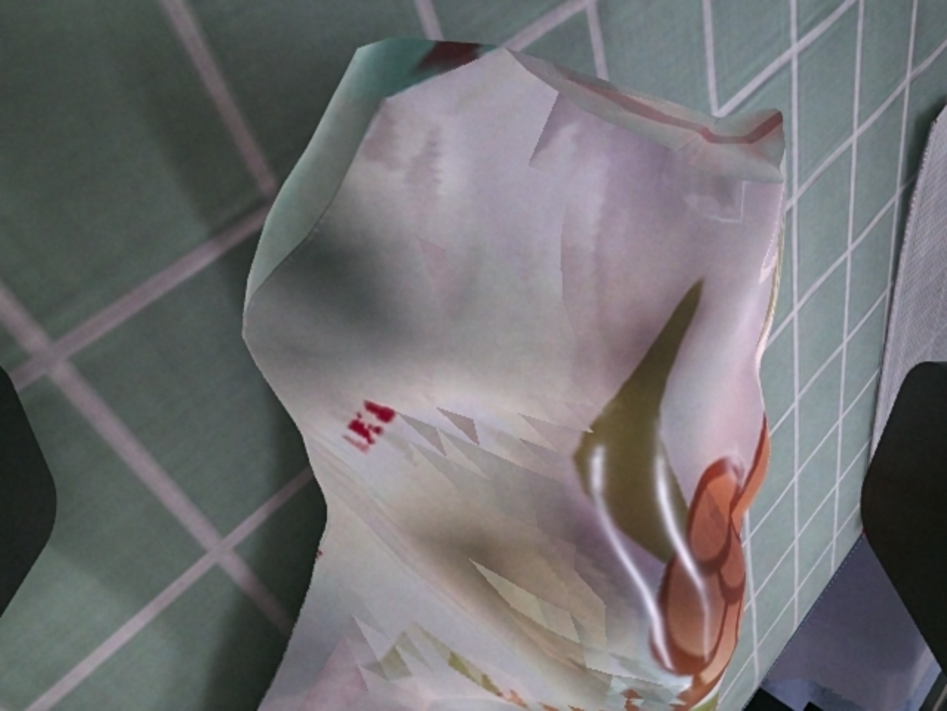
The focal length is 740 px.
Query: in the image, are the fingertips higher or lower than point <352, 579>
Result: In the image, the fingertips appear higher than point <352, 579>.
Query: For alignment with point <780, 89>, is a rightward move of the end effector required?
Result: Yes.
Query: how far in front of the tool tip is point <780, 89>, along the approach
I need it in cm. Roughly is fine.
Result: Estimated 15 cm.
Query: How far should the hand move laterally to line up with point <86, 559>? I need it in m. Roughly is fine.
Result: Around 0.06 m to the left.
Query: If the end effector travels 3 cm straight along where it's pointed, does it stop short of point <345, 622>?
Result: No.
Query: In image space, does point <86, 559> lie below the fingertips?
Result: Yes.
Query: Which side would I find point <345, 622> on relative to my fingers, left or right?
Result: For point <345, 622>, it's left.
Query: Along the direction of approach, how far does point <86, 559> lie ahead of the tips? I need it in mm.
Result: 16 mm more.
